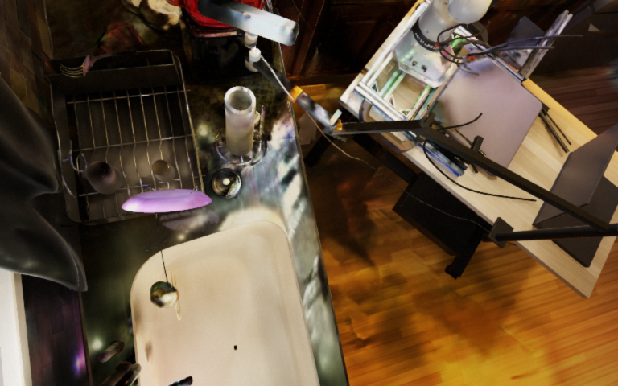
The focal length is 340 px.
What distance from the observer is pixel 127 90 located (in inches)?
35.34

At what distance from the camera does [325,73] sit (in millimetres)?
1916

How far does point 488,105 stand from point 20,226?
54.11 inches

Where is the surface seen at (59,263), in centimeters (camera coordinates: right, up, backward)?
(-46.6, -13.1, -64.3)

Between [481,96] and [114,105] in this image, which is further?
[481,96]

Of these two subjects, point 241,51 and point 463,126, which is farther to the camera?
point 463,126

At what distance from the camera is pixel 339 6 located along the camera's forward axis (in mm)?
1379

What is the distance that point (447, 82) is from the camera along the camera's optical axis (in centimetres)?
128.6

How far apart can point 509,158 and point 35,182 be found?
4.458 feet

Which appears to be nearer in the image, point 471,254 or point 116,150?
point 116,150

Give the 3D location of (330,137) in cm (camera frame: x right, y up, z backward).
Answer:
(11.7, 30.2, -189.0)

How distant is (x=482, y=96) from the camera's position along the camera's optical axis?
4.117 feet

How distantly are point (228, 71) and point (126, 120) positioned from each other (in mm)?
297

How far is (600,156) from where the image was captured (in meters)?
1.105

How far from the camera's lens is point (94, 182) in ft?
2.510

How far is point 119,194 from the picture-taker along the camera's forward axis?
868 millimetres

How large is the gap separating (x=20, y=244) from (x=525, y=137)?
1.473 metres
